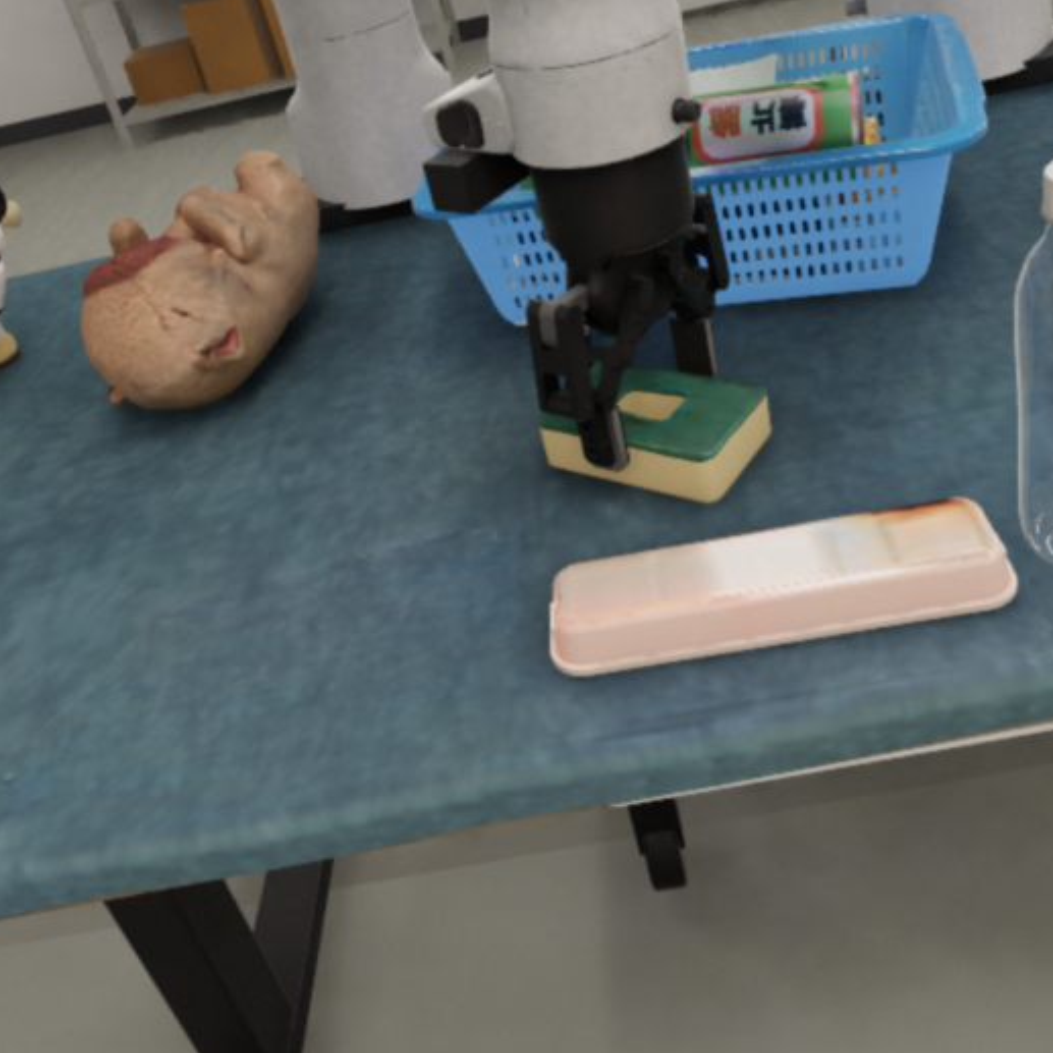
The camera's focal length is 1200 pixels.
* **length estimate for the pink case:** 7.5 inches
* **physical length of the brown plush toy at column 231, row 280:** 7.2 inches
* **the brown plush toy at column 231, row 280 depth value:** 30.6 inches
